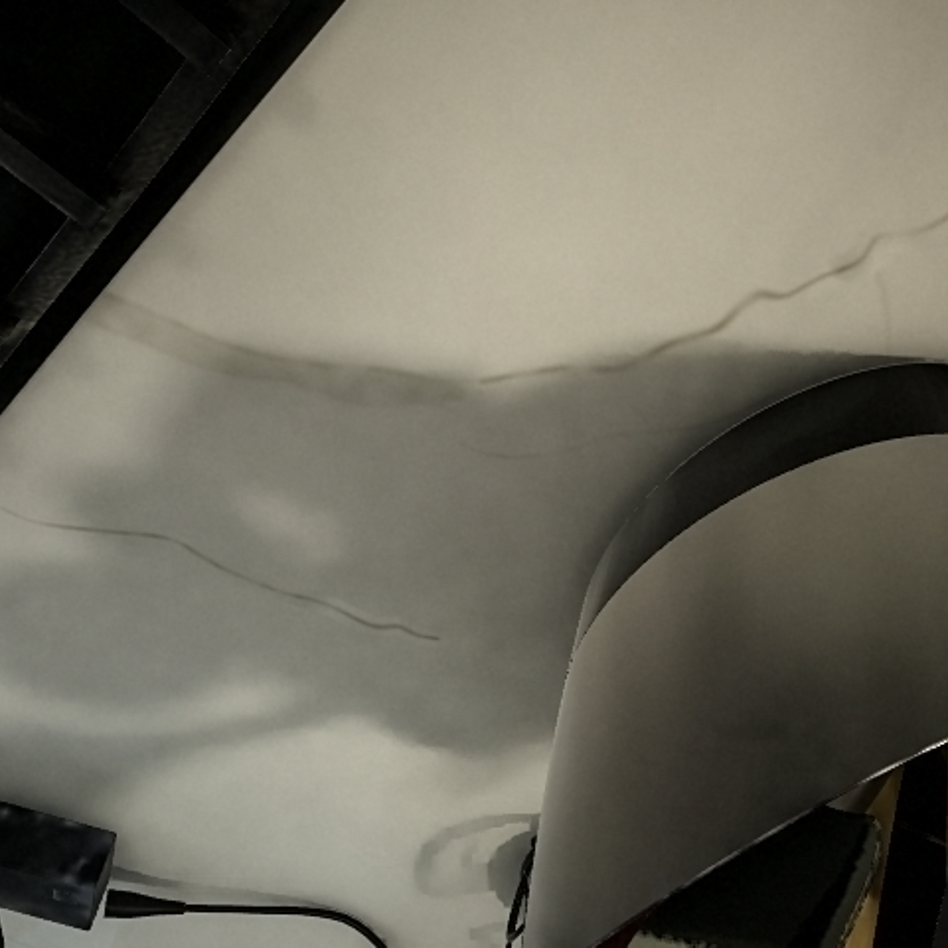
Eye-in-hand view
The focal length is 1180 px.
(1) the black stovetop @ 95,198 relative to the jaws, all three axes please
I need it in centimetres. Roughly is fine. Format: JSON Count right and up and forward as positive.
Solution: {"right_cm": -9, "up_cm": 0, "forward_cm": 23}
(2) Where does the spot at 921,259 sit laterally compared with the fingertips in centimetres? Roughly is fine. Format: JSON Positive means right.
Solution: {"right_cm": 14}
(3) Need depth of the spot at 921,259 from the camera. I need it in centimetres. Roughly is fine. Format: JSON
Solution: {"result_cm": 32}
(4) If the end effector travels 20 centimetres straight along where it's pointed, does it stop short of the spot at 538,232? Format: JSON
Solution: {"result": true}
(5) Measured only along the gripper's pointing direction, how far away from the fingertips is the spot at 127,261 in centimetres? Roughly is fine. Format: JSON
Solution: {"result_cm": 28}
